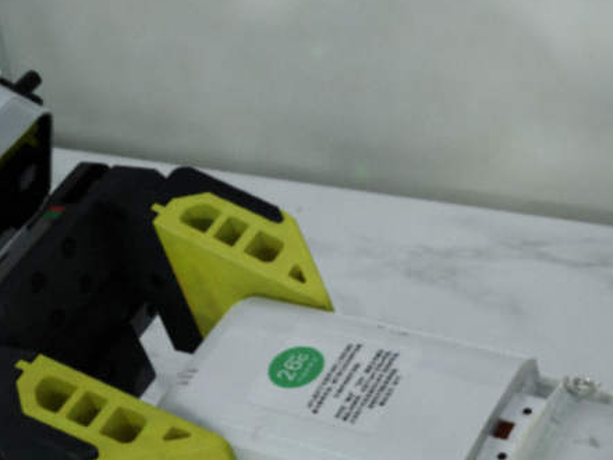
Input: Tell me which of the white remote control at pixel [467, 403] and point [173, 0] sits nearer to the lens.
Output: The white remote control at pixel [467, 403]
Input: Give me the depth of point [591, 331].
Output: 74.1cm
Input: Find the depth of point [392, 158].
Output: 94.7cm
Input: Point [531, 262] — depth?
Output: 81.3cm
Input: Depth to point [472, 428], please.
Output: 41.3cm
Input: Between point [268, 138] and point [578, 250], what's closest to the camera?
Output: Point [578, 250]
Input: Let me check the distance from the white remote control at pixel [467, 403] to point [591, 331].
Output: 33.3cm
